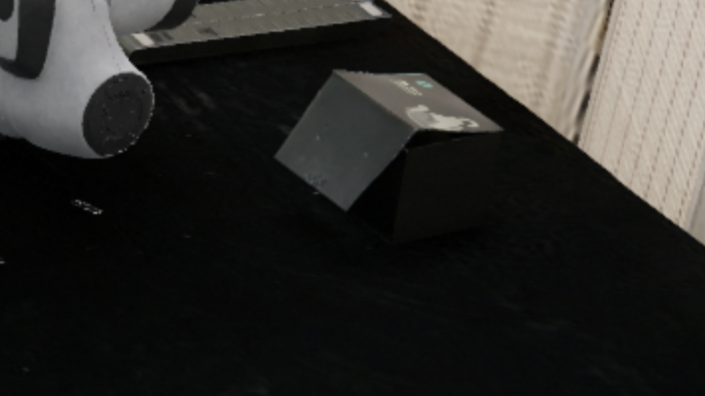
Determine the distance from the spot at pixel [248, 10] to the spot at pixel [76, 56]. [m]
0.45 m
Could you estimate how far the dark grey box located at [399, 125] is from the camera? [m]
3.56 m
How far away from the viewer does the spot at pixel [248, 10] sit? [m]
3.89 m
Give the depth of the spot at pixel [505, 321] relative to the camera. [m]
3.53 m
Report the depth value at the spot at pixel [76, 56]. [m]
3.46 m
